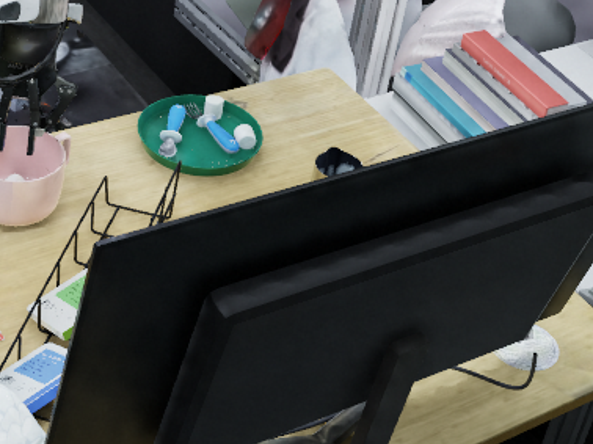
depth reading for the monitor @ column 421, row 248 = 1.31m
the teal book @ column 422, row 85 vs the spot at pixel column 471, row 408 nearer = The spot at pixel column 471, row 408
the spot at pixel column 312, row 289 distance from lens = 1.25m
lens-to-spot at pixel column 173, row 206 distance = 1.89m
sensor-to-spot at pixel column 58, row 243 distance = 1.84m
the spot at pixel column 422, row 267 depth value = 1.33m
